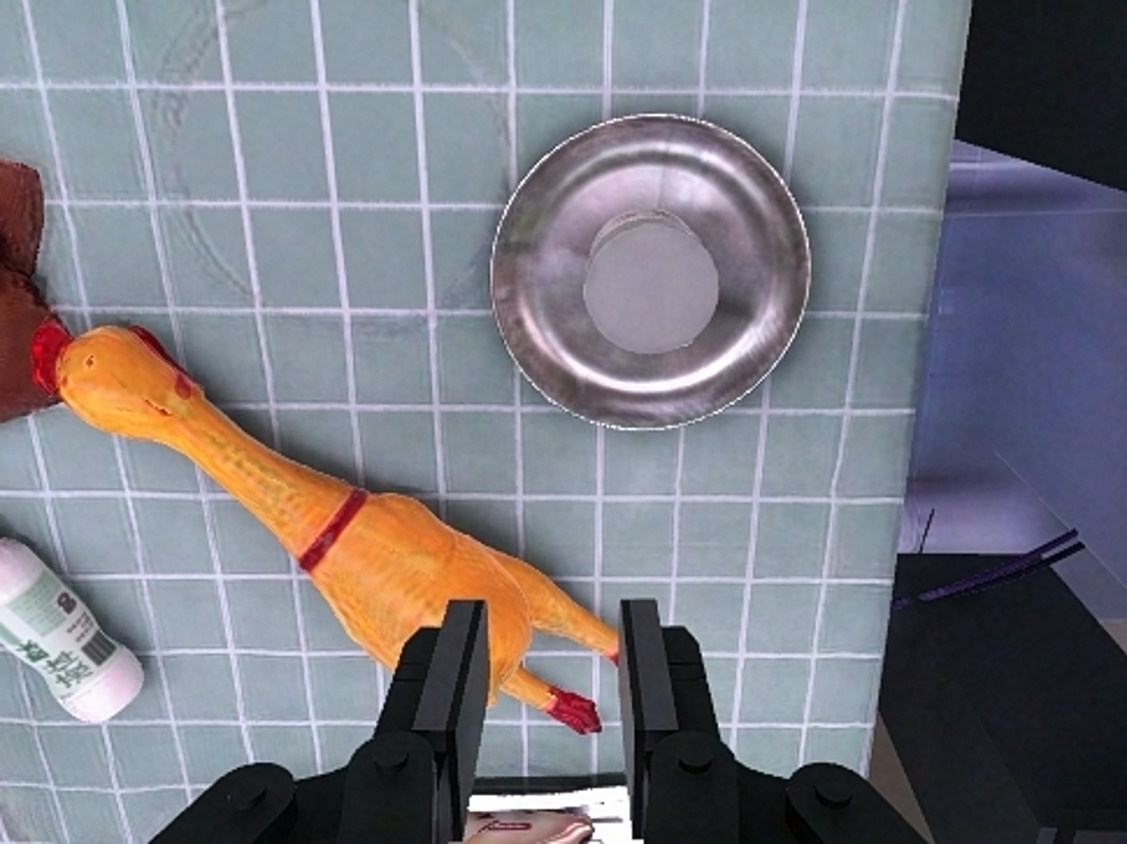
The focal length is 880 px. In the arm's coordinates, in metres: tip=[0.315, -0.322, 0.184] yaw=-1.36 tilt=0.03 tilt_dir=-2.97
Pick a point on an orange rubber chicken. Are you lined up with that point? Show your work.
Orange rubber chicken: pixel (365, 573)
Going straight down, the gripper lands at: (571, 290)
Error right in the picture ≈ -0.090 m
Error up in the picture ≈ -0.115 m
Picture right, in the arm's axes = (cos(yaw), sin(yaw)) = (cos(-1.36), sin(-1.36)) = (0.209, -0.978)
Picture up, in the arm's axes = (-sin(yaw), cos(yaw)) = (0.978, 0.209)
Move = error right · picture right + error up · picture up = -0.090 · (0.209, -0.978) + (-0.115) · (0.978, 0.209) = (-0.131, 0.064) m
Goal = tip + move = (0.315, -0.322) + (-0.131, 0.064) = (0.184, -0.258) m
Length of the move = √((-0.131)² + 0.064²) = 0.146 m
Lined up (within 0.02 m)? 0.146 ≥ 0.02, so no
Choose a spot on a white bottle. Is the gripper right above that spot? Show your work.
White bottle: pixel (75, 670)
Going straight down, the gripper lands at: (571, 290)
Error right in the picture ≈ -0.244 m
Error up in the picture ≈ -0.184 m
Picture right, in the arm's axes = (cos(yaw), sin(yaw)) = (cos(-1.36), sin(-1.36)) = (0.209, -0.978)
Picture up, in the arm's axes = (-sin(yaw), cos(yaw)) = (0.978, 0.209)
Move = error right · picture right + error up · picture up = -0.244 · (0.209, -0.978) + (-0.184) · (0.978, 0.209) = (-0.231, 0.200) m
Goal = tip + move = (0.315, -0.322) + (-0.231, 0.200) = (0.084, -0.122) m
Length of the move = √((-0.231)² + 0.200²) = 0.306 m
Lined up (within 0.02 m)? 0.306 ≥ 0.02, so no
